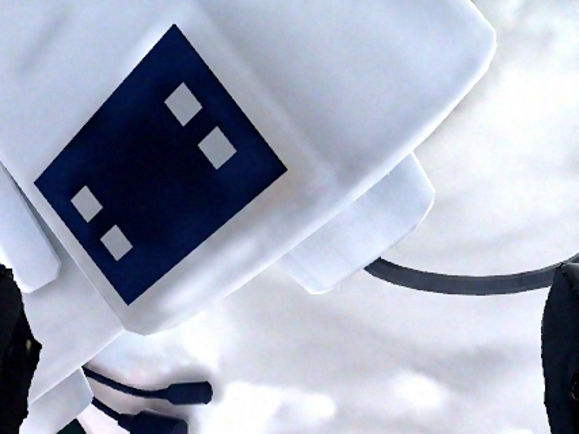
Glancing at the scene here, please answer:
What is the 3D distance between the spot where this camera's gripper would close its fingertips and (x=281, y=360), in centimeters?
23.0

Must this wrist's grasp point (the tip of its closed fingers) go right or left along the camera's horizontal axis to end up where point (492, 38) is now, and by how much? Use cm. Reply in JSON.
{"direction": "right", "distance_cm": 5.3}

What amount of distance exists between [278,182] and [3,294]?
0.063 metres

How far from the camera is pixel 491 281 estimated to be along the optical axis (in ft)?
0.662

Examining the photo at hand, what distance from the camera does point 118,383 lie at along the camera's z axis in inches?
14.31

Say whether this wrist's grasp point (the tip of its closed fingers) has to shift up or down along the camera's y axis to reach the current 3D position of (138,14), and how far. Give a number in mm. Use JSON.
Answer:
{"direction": "up", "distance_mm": 52}

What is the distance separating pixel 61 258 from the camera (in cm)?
25.6

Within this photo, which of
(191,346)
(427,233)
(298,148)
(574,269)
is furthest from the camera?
(191,346)

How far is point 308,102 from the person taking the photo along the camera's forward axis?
0.139 meters

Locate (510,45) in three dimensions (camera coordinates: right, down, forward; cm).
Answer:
(7.5, -5.8, 23.9)

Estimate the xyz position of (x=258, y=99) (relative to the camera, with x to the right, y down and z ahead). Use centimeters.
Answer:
(-0.6, -2.3, 13.7)

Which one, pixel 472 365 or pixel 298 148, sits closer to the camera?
pixel 298 148

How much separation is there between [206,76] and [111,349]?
251mm

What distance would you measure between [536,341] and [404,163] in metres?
0.115

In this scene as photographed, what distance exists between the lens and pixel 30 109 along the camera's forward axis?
0.162 metres

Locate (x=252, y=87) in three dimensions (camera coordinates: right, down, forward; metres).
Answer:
(-0.007, -0.025, 0.137)

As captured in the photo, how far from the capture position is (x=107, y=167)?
0.157 meters

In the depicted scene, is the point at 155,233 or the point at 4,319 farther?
the point at 155,233

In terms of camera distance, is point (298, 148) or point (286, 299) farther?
point (286, 299)

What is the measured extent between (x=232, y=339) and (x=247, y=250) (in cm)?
18.4

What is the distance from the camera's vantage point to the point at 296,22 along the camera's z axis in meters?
0.143

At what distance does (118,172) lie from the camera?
0.156 m

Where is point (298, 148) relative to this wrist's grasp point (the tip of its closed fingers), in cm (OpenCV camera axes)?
(0.2, -2.4, 4.0)

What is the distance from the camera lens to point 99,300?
26.1cm

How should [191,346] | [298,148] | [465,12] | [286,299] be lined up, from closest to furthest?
[298,148]
[465,12]
[286,299]
[191,346]

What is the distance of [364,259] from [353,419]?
0.483ft

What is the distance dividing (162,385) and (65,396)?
0.079m
